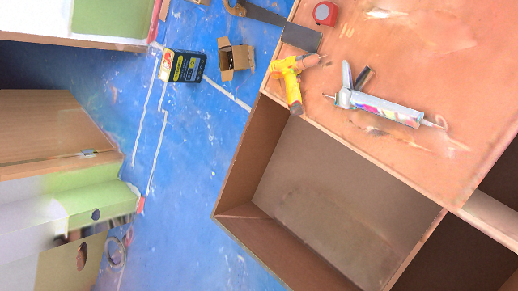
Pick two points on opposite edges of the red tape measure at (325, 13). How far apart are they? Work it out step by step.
Real size ≈ 8.1 cm
Endpoints: (313, 10), (337, 16)
Size in the image = √((337 − 313)² + (16 − 10)²) = 25 px
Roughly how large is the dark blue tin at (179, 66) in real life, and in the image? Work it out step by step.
Real size ≈ 24.5 cm
Endpoints: (160, 64), (203, 69)
Size in the image = √((203 − 160)² + (69 − 64)²) = 43 px
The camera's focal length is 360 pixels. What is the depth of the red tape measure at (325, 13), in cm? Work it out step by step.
Depth = focal length × real size ÷ size in the image = 360 × 8.1 ÷ 25 = 116.6 cm
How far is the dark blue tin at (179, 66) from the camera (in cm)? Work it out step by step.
Depth = focal length × real size ÷ size in the image = 360 × 24.5 ÷ 43 = 205.1 cm
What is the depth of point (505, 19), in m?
0.936
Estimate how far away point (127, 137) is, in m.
2.561
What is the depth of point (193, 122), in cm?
214.9
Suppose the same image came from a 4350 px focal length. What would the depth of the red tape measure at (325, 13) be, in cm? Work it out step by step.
Depth = focal length × real size ÷ size in the image = 4350 × 8.1 ÷ 25 = 1409.4 cm
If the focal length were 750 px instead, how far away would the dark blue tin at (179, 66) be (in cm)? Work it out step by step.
Depth = focal length × real size ÷ size in the image = 750 × 24.5 ÷ 43 = 427.3 cm
